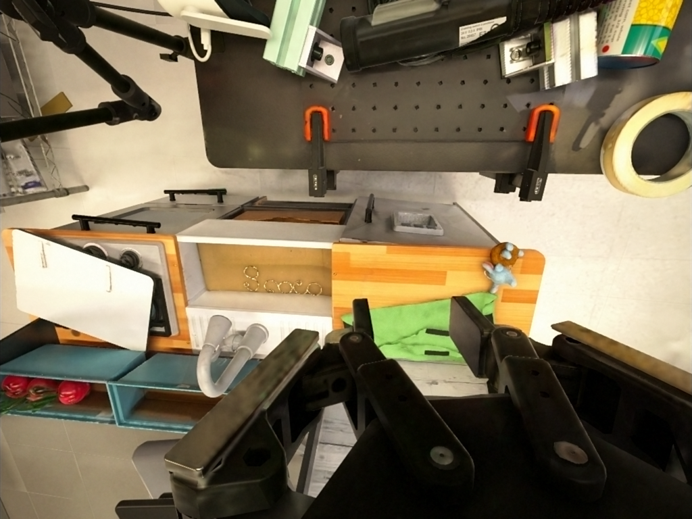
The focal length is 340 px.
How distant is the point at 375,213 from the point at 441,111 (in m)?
0.49

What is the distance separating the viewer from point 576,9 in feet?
1.01

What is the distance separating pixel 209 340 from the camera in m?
0.55

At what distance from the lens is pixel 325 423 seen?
554mm

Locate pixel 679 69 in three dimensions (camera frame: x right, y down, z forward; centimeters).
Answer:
(37.0, -21.0, 37.3)

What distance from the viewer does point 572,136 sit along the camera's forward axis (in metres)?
0.41

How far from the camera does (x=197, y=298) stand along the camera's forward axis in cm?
78.6

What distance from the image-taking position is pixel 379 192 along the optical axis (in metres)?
1.17

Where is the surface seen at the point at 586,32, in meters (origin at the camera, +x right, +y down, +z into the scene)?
(0.235, -0.222, 0.329)

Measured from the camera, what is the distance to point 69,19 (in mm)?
256

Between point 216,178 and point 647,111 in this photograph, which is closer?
point 647,111

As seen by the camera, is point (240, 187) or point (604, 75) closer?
point (604, 75)

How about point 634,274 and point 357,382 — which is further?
point 634,274

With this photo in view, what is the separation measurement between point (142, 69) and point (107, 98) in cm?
17.5

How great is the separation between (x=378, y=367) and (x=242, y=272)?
2.446ft

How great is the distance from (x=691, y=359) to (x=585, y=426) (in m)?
1.71

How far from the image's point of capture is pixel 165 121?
1.17m
